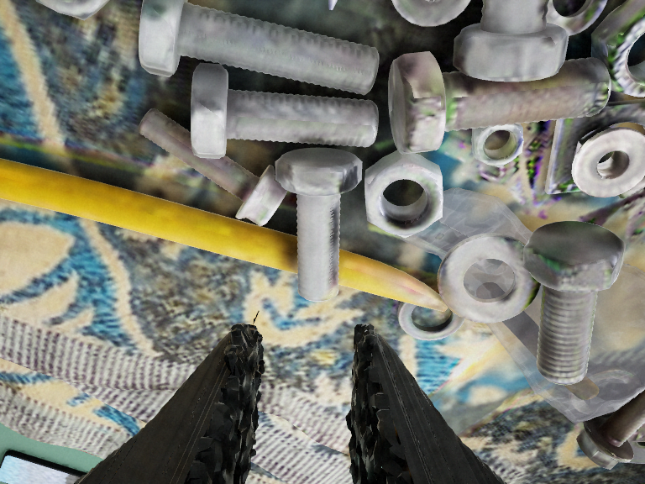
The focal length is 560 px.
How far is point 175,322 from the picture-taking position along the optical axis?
0.522 ft

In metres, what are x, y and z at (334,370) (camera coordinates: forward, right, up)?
(0.169, 0.004, -0.039)

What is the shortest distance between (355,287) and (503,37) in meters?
0.068

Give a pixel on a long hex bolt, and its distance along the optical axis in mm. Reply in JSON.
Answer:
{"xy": [157, 42], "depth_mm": 99}

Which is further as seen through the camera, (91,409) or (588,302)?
(91,409)

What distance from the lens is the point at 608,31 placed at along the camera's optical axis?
0.108 metres

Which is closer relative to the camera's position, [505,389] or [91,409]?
[505,389]

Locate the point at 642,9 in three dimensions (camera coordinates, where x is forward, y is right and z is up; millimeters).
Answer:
(103, 59, 43)

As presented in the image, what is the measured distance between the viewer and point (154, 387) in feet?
0.587

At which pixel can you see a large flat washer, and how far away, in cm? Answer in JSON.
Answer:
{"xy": [523, 287], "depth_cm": 13.7}

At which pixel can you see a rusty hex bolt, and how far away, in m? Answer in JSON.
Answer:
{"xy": [465, 97], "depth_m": 0.107}

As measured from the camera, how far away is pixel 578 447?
0.188 m

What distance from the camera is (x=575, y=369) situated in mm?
134

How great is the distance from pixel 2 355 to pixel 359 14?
14.3 centimetres

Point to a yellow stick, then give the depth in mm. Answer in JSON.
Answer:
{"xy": [263, 240], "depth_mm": 134}

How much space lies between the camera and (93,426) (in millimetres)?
199

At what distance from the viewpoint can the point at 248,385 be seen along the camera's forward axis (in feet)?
0.274

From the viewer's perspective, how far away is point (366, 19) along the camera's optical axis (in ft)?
0.370

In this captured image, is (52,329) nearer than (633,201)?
No

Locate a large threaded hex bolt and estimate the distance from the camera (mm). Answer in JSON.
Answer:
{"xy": [568, 287], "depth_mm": 118}

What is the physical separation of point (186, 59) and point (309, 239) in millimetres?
46

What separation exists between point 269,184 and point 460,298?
0.057 m
